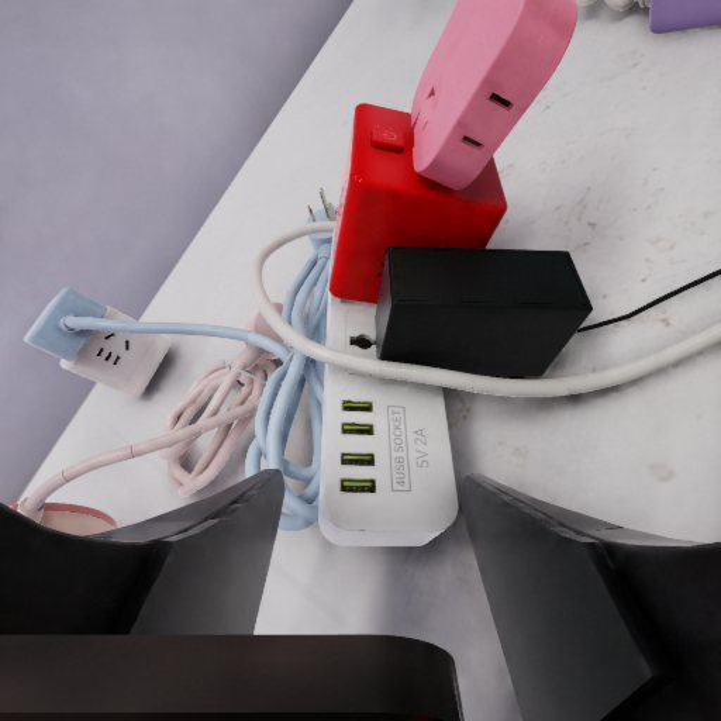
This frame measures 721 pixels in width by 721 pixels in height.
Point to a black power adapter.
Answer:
(462, 320)

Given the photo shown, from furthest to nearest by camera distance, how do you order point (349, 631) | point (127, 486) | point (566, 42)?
point (127, 486) → point (349, 631) → point (566, 42)

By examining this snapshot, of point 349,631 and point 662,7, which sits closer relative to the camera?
point 349,631

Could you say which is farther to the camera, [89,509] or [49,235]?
[49,235]

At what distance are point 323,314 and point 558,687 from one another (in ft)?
0.677

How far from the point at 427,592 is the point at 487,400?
0.275ft

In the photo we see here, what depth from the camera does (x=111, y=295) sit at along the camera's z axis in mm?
443

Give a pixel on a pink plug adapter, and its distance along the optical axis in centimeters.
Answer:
(493, 40), 10.5 centimeters

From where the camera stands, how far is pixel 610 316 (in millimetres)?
171

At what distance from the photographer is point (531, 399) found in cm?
17.2

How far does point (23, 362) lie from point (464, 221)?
0.453 m

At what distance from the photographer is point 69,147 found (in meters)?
0.391

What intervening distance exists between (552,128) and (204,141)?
0.414m

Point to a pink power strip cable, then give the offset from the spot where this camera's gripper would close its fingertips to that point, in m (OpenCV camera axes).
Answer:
(227,418), offset (-0.077, -0.003, 0.086)

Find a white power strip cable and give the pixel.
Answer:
[586,380]

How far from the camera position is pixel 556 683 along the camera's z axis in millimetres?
77

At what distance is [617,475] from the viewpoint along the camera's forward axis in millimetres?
143

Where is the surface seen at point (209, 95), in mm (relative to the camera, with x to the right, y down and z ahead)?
(-183, -322, 480)

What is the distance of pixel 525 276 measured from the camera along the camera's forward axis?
0.144 meters

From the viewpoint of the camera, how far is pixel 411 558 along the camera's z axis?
6.57 inches

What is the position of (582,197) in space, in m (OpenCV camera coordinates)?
(0.116, -0.085, 0.207)

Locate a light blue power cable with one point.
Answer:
(178, 328)
